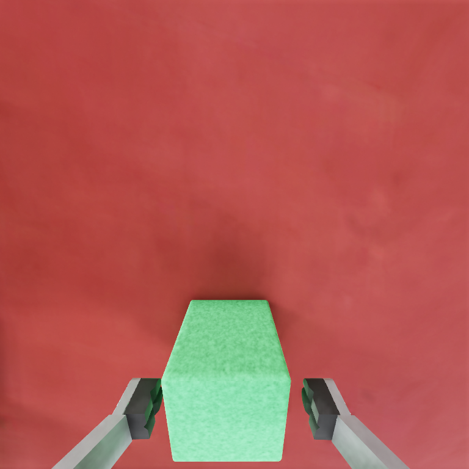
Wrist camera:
breadth of the green block ... 5.6 cm
